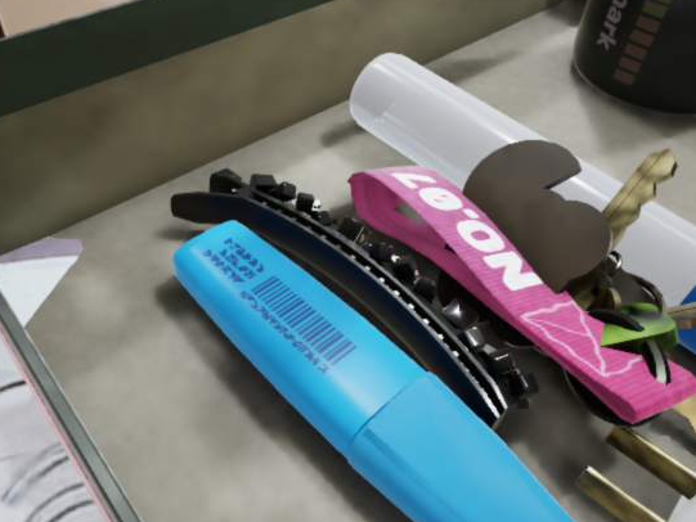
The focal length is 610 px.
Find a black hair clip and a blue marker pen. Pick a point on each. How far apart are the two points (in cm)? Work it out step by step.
Black hair clip: pixel (353, 257), depth ≈ 15.0 cm
Blue marker pen: pixel (328, 373), depth ≈ 12.4 cm
Offset in the image plane ≈ 2.4 cm
Depth offset = 15.0 - 12.4 = 2.6 cm
Total distance = √(offset in the image plane² + depth offset²) = √(2.4² + 2.6²) = 3.5 cm
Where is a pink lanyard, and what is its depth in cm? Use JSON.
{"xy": [519, 229], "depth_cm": 14.9}
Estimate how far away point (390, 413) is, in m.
0.118
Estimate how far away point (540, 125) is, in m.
0.213
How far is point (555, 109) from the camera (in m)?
0.220
